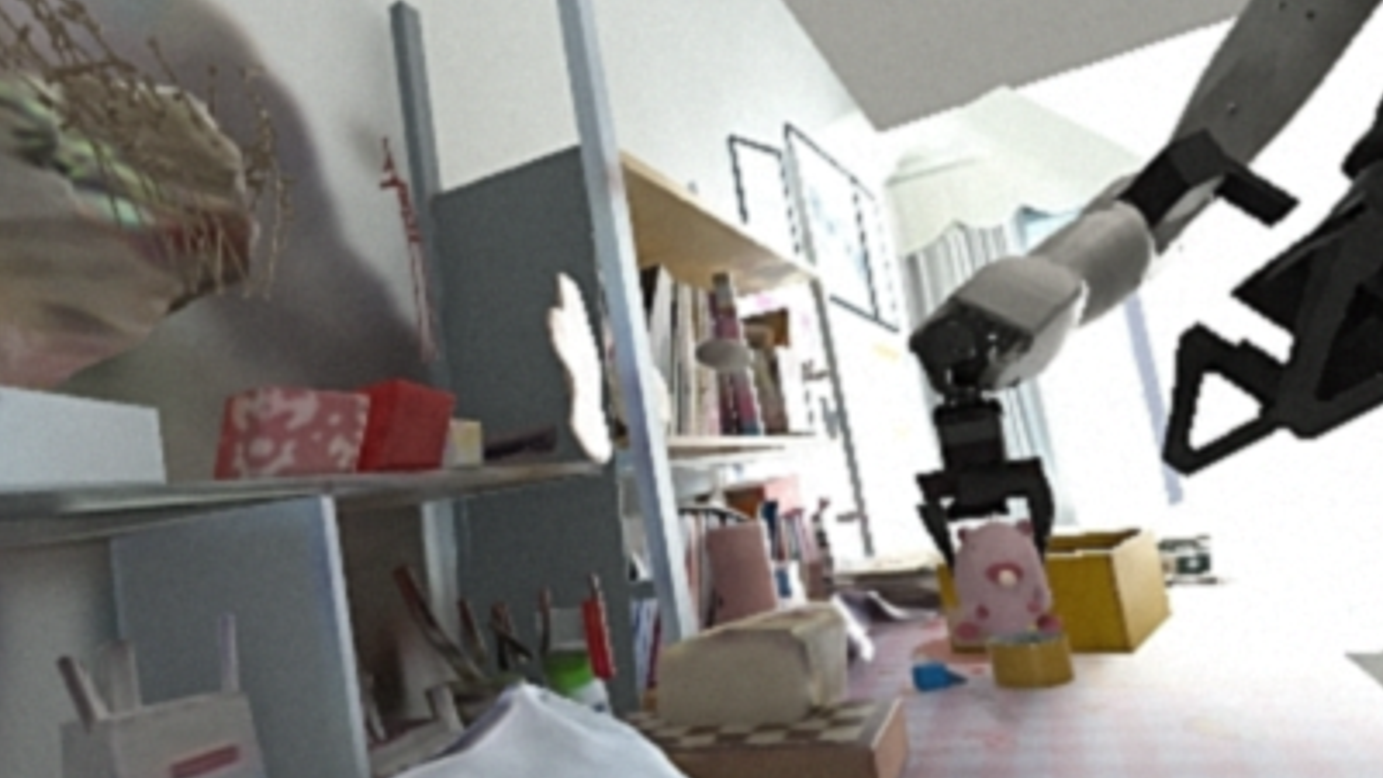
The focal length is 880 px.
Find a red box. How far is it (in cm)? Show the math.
Location: (413, 433)
Opposite edges: (403, 380), (407, 470)
Size in pixels = √((407 - 403)² + (470 - 380)²) = 90 px
True size ≈ 7.2 cm
Distance from the camera = focal length × true size / size in pixels = 880 × 7.2 / 90 = 70.4 cm
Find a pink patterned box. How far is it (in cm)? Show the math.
Location: (281, 430)
Opposite edges: (221, 432), (363, 432)
Size in pixels = 363 - 221 = 142 px
True size ≈ 9.8 cm
Distance from the camera = focal length × true size / size in pixels = 880 × 9.8 / 142 = 60.7 cm
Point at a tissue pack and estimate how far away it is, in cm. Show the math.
Location: (752, 665)
Opposite edges: (657, 668), (846, 660)
Size in pixels = √((846 - 657)² + (668 - 660)²) = 189 px
True size ≈ 17.3 cm
Distance from the camera = focal length × true size / size in pixels = 880 × 17.3 / 189 = 80.6 cm
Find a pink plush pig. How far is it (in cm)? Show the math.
Location: (994, 565)
Opposite edges: (998, 515), (1008, 636)
Size in pixels = √((1008 - 998)² + (636 - 515)²) = 121 px
True size ≈ 9.7 cm
Distance from the camera = focal length × true size / size in pixels = 880 × 9.7 / 121 = 70.5 cm
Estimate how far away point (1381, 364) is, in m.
0.39
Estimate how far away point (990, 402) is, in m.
0.78
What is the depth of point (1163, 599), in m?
1.18
